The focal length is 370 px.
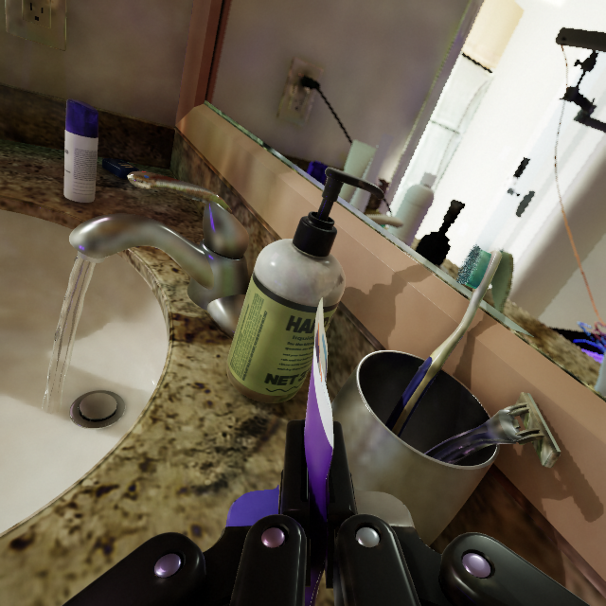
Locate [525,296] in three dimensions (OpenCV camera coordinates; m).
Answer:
(0.124, -0.003, 0.208)

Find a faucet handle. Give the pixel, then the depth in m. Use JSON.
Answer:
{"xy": [218, 227], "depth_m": 0.350}

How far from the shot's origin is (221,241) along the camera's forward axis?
1.165 feet

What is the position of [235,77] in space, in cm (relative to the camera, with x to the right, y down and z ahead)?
(-9.4, -31.3, 51.6)

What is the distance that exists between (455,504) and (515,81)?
8.97 inches

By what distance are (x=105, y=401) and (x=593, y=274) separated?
0.460m

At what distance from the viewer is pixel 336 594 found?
0.249 feet

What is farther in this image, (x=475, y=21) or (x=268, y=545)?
(x=475, y=21)

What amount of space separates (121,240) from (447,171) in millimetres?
258

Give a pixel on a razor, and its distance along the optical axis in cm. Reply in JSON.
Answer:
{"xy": [499, 432], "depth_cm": 17.8}

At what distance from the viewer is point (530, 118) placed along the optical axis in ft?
0.672

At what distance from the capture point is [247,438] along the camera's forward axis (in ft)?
0.883

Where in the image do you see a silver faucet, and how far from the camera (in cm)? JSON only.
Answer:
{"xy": [224, 274], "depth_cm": 37.0}

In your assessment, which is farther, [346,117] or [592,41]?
[346,117]

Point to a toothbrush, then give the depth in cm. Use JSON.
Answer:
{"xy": [402, 411], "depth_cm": 21.5}

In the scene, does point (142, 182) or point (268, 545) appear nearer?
point (268, 545)

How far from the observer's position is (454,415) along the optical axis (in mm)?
223

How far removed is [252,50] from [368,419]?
1.608 ft

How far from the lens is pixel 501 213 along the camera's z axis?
0.717 ft

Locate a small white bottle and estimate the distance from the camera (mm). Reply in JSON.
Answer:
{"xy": [83, 149], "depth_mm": 459}

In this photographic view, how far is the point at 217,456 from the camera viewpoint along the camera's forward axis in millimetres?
249

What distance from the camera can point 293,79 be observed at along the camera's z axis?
1.305ft
